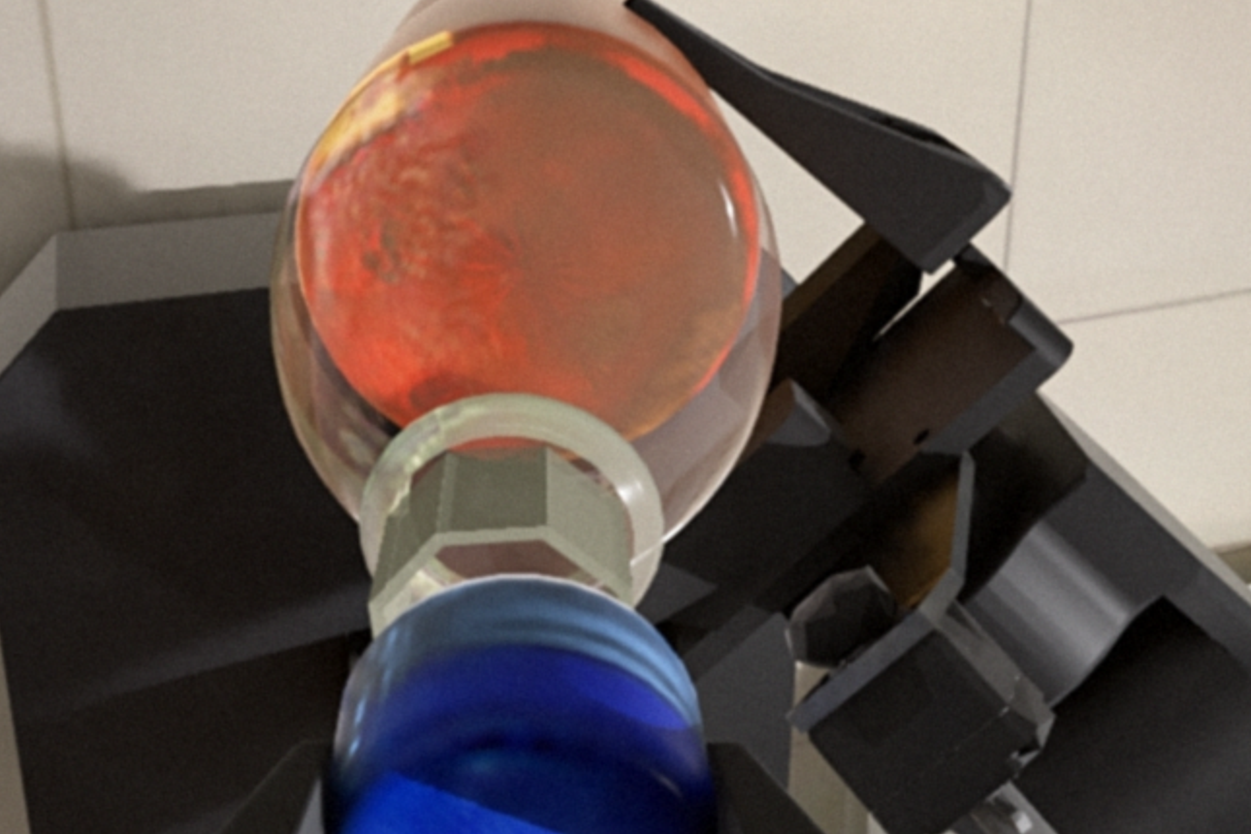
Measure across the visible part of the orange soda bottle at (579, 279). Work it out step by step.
Actual span ≈ 7.2 cm
Edges: (271, 312), (779, 259)
Span in the image = sqrt((779 - 271)^2 + (312 - 259)^2) = 511 px
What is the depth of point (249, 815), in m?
0.088
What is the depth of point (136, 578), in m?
0.835
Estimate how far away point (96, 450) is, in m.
0.802
